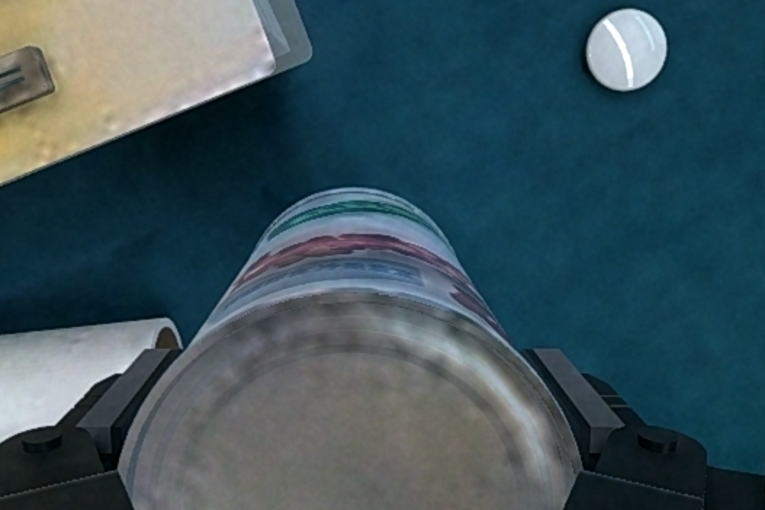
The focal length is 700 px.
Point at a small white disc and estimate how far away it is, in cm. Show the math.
Position in the image: (626, 53)
Edge pixels: (626, 8), (626, 89)
Size in pixels = 89 − 8 = 81 px
True size ≈ 3.0 cm
Distance from the camera = focal length × true size ÷ size in pixels = 700 × 3.0 ÷ 81 = 25.9 cm
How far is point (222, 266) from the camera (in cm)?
28.2
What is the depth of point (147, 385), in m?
0.115
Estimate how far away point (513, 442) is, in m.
0.097
